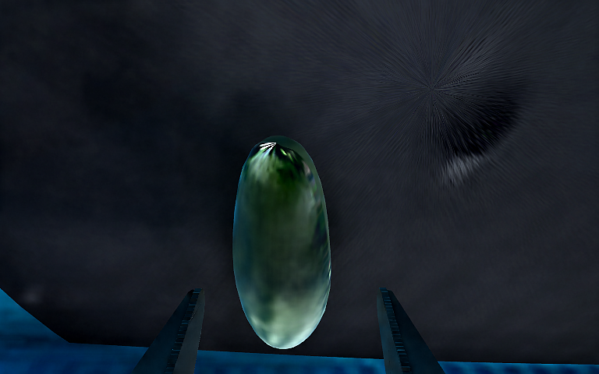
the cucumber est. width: 2.4cm.
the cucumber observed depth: 8.9cm.
